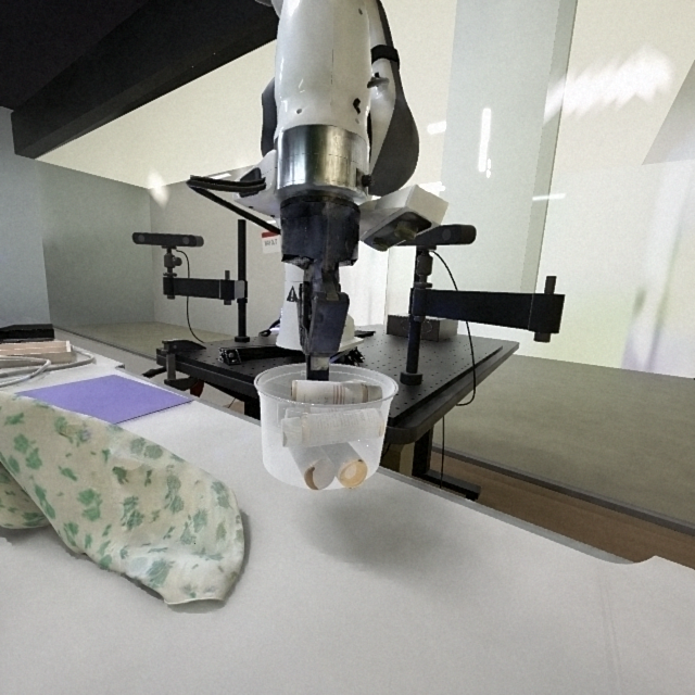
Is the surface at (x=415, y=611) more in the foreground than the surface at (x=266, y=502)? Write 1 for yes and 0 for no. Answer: 1
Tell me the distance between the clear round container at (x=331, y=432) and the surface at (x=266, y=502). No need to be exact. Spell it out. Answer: Fourteen centimetres.
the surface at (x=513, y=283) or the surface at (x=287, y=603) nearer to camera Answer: The surface at (x=287, y=603).
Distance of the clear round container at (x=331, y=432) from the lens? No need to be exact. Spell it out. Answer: Twenty-three centimetres.
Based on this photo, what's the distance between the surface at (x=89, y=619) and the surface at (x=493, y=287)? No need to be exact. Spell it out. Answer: One hundred eighty-three centimetres.
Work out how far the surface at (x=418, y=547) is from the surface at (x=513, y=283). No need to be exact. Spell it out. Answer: One hundred sixty-six centimetres.
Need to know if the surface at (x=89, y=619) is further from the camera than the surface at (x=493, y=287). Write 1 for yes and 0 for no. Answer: 0
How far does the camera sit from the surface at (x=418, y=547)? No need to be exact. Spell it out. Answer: Twenty-seven centimetres.
